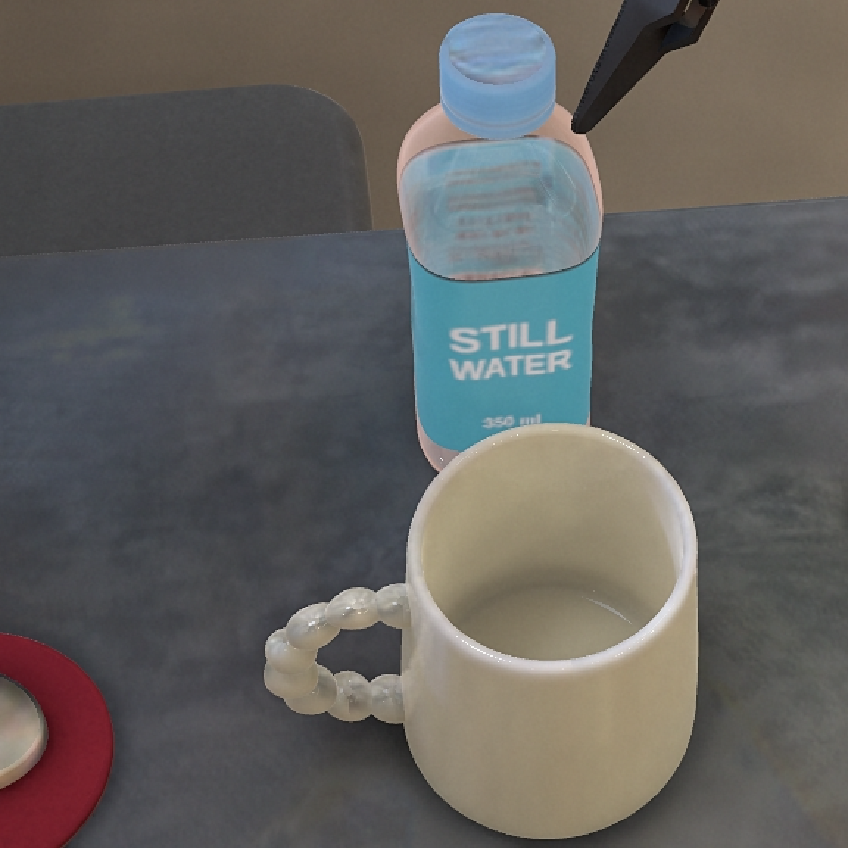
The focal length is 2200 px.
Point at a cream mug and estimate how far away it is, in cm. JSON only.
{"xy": [541, 694], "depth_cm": 58.1}
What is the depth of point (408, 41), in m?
1.909
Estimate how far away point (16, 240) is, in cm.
139.7
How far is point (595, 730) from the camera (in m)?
0.598
